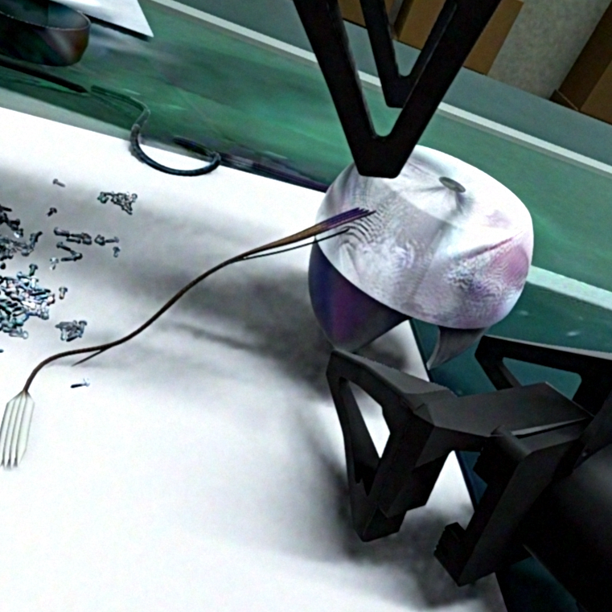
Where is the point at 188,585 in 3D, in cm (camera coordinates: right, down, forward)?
(-4.0, 9.6, 17.8)

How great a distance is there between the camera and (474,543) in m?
0.177

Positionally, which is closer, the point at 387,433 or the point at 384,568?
the point at 384,568

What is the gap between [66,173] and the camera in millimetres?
346

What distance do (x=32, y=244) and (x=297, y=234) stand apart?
0.490 feet

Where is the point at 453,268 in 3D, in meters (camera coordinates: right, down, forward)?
(0.061, -0.015, 0.216)

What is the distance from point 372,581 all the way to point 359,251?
0.132 metres

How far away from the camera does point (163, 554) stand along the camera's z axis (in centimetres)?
18.3

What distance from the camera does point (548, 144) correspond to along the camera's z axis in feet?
2.788

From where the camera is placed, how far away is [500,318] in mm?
243

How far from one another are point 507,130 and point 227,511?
0.800m

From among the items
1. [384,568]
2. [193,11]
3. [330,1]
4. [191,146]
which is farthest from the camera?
[193,11]

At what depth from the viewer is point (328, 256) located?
24.1 centimetres

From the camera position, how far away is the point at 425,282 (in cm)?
21.9

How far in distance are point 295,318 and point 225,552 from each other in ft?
0.474

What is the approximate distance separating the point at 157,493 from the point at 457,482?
0.459 feet

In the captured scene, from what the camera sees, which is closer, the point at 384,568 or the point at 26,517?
the point at 26,517

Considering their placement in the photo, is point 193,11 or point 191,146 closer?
point 191,146

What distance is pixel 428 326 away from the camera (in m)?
0.348

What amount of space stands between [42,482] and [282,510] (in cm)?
9.1

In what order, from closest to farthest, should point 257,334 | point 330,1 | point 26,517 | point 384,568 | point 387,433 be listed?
point 330,1 → point 26,517 → point 384,568 → point 387,433 → point 257,334

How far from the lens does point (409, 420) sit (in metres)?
0.170

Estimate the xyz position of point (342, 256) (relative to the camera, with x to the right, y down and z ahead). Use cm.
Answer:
(1.6, -2.1, 23.3)
